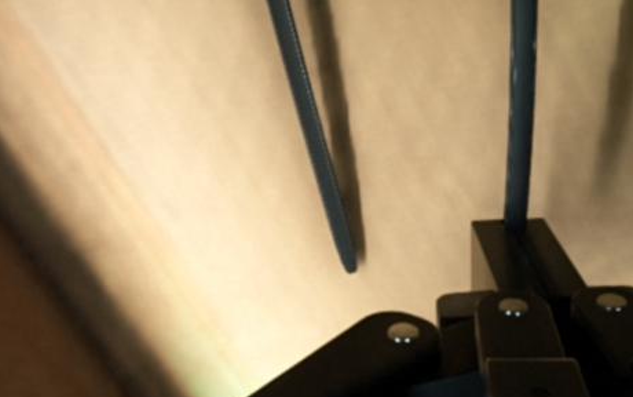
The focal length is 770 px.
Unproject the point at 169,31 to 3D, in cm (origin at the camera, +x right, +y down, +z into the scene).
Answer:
(-3.4, -3.9, 17.7)

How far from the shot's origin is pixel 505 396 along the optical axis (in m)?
0.09

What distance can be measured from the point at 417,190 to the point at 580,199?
0.133ft

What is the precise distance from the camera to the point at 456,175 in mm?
188

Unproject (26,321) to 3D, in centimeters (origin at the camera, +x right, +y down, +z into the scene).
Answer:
(-7.2, 3.0, 19.0)

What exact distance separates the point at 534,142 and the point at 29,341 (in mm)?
132

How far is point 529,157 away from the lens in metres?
0.15

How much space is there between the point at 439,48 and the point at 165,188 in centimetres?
7.5

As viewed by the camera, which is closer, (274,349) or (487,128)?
(487,128)

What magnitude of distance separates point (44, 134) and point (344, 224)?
76 mm

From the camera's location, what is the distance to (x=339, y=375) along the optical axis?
0.11 m

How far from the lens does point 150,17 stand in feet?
0.58

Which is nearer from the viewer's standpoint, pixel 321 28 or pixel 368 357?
pixel 368 357

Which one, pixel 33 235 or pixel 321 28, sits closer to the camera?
pixel 321 28

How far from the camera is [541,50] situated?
17.6 centimetres

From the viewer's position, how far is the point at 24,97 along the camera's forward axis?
184mm

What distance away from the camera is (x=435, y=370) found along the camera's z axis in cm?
11.6
